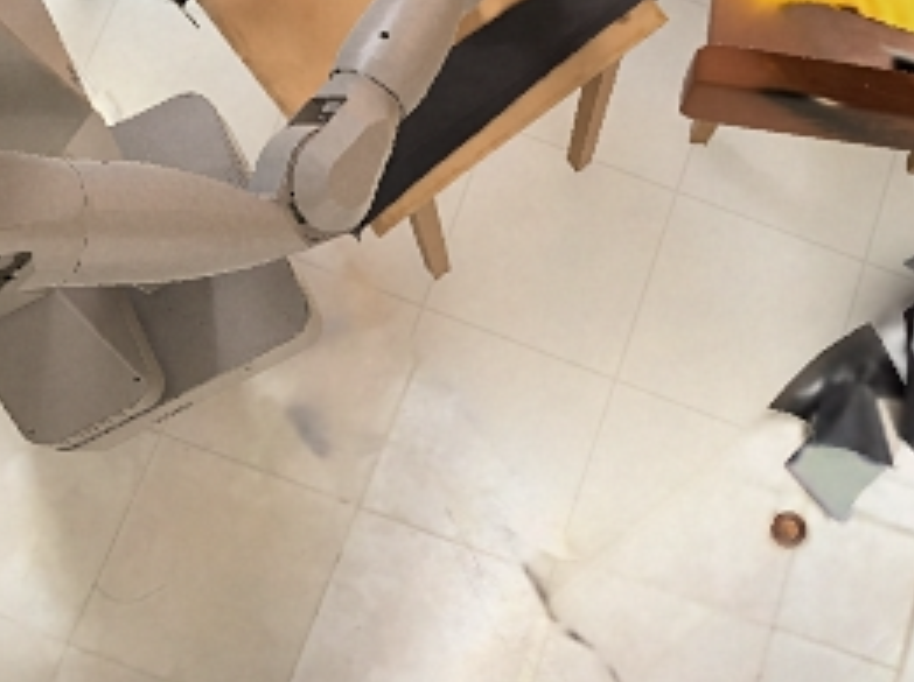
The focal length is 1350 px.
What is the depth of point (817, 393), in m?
2.63
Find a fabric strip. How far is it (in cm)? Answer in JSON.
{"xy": [548, 19], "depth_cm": 182.9}
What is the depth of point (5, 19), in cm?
120.0
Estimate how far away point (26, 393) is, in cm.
217.2
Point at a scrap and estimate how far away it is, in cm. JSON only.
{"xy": [873, 403], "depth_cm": 262.7}
